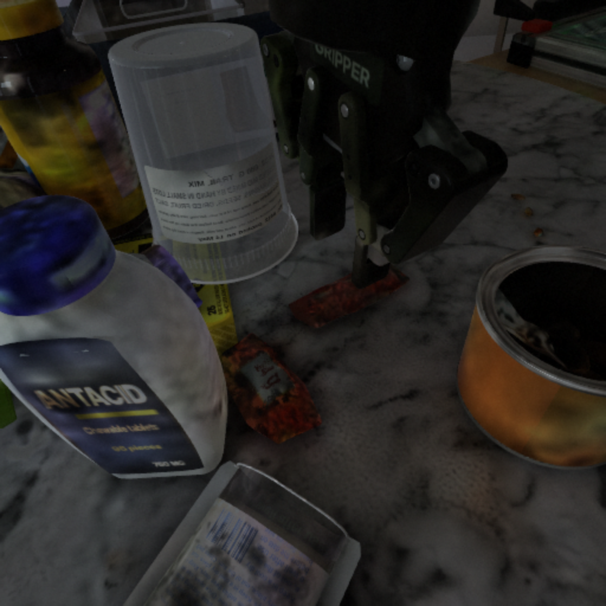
depth reading for the translucent plastic container at (224, 155) - 25cm.
depth reading for the red wrapped sweet at (271, 400) - 22cm.
depth reading for pixel (380, 227) - 19cm.
depth reading for the white bottle at (147, 403) - 15cm.
depth reading for pixel (342, 408) - 23cm.
depth reading for pixel (185, 316) - 15cm.
